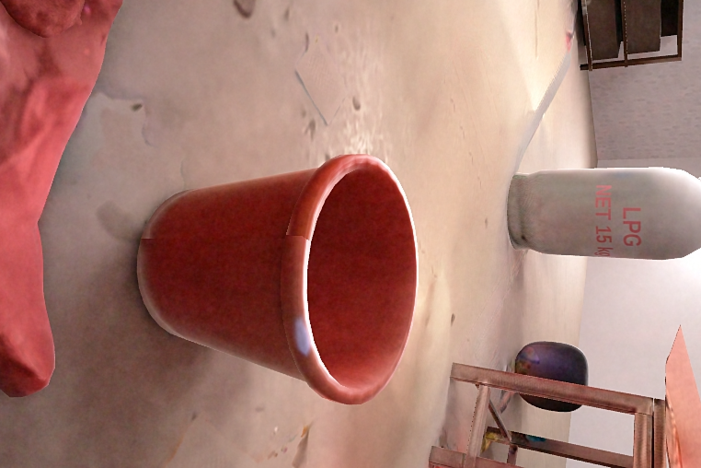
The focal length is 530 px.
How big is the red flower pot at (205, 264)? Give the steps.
True span ~ 28.2 cm
Opposite edges: (165, 200), (416, 305)
Apparent span = sqrt((416 - 165)**2 + (305 - 200)**2) = 272 px
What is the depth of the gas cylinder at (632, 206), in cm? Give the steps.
True span ~ 28.6 cm
Opposite edges: (632, 167), (632, 258)
Apparent span = 258 - 167 = 91 px
Depth = focal length * true span / apparent span = 530 * 28.6 / 91 = 166.6 cm
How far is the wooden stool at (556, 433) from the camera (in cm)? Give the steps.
True span ~ 39.1 cm
Opposite edges: (472, 419), (665, 453)
Apparent span = sqrt((665 - 472)**2 + (453 - 419)**2) = 196 px
Depth = focal length * true span / apparent span = 530 * 39.1 / 196 = 105.7 cm
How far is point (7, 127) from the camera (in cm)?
38.3
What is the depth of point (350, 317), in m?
0.595
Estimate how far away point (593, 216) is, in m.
1.617
